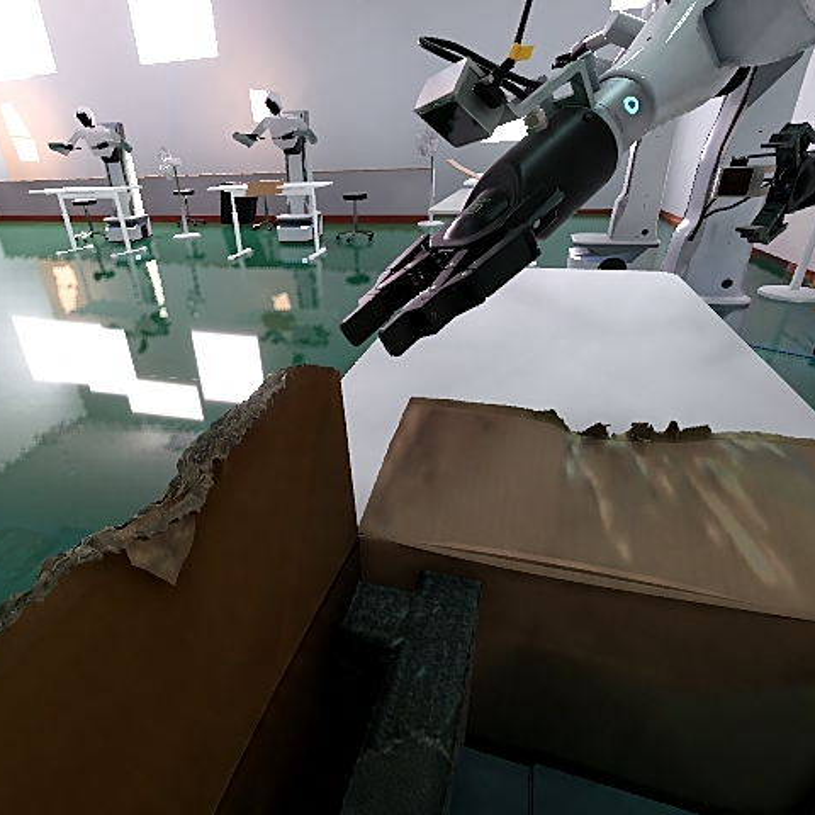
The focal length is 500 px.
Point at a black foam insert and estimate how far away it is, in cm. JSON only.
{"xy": [393, 680], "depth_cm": 27.1}
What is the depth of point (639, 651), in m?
0.322
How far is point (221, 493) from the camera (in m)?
0.203
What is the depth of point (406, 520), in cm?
35.4
